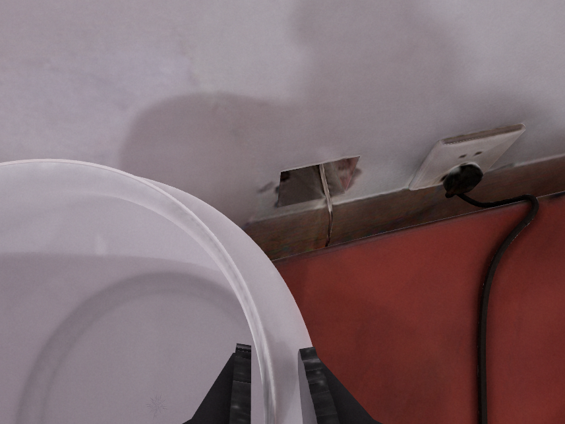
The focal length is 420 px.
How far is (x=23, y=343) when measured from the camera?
0.201m

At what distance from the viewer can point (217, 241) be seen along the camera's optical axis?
0.092 meters

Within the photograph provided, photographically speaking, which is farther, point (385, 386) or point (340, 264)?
point (340, 264)

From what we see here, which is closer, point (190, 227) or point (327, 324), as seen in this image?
point (190, 227)

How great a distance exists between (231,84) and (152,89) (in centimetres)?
4.7

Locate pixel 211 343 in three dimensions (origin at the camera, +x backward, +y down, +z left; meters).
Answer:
(-0.234, 0.071, 0.039)

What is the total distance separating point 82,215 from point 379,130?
0.250 metres

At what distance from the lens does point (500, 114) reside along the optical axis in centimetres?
37.0

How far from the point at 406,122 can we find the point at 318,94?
0.325 ft

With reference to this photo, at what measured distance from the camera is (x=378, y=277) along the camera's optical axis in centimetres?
34.0

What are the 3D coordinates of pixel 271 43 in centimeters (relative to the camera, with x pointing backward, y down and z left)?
(-22.5, -9.4, 0.6)

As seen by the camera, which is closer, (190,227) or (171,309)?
(190,227)

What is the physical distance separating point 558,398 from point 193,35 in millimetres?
339

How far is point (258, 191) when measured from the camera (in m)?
0.381

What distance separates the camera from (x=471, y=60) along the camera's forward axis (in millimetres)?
289

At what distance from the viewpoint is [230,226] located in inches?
4.63

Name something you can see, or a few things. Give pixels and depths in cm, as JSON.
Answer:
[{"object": "white wall socket", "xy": [449, 159], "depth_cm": 40.8}]

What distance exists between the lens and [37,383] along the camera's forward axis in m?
0.217
